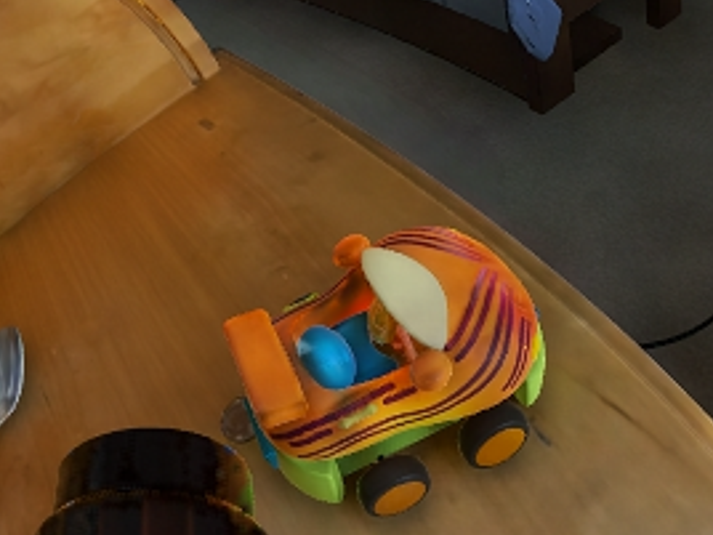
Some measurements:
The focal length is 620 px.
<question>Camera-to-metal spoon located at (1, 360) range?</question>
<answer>33.5 centimetres</answer>
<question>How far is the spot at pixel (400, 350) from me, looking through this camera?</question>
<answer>24.4 centimetres</answer>
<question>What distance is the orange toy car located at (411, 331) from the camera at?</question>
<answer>20.6 centimetres</answer>
